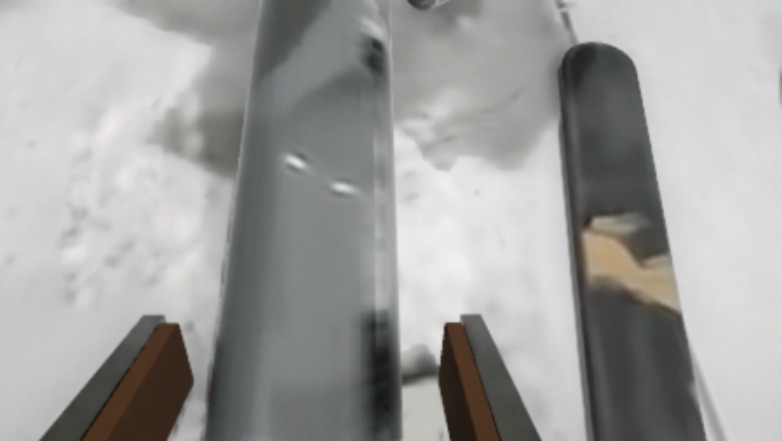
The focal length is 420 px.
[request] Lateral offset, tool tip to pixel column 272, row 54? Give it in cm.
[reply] Left 0.9 centimetres
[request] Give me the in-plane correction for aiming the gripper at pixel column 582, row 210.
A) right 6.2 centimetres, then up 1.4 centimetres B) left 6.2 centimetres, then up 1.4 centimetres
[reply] A
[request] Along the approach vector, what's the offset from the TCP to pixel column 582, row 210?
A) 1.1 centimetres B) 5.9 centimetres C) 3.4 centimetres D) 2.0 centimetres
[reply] C
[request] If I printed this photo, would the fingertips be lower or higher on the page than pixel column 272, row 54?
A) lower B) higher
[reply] A
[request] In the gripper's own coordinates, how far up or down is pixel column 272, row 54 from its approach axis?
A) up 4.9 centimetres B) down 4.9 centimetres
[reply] A
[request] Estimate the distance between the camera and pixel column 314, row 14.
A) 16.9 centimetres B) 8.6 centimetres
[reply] B
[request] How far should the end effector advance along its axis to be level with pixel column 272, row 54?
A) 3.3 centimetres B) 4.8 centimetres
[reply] A
